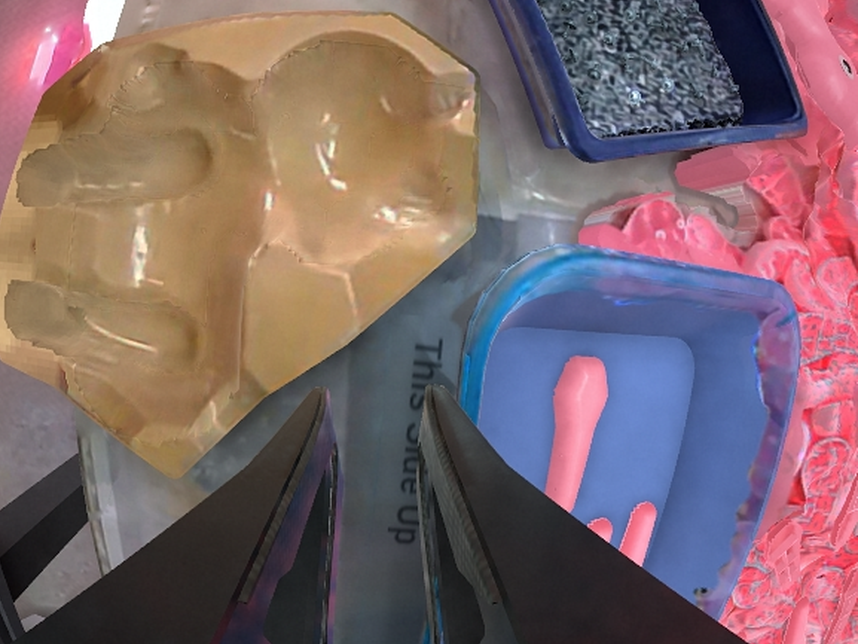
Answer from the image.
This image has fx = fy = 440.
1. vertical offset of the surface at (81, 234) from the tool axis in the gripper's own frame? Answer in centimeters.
up 1.9 centimeters
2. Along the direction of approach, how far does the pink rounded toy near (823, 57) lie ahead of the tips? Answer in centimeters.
approx. 12.0 centimeters
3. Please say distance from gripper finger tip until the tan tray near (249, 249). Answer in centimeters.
approx. 8.6 centimeters
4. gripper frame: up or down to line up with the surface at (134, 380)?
down
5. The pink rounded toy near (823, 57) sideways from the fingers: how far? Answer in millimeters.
right 266 millimeters
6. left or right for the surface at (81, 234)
left
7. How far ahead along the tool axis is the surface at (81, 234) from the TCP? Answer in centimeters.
approx. 6.5 centimeters
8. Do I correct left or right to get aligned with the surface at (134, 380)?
left
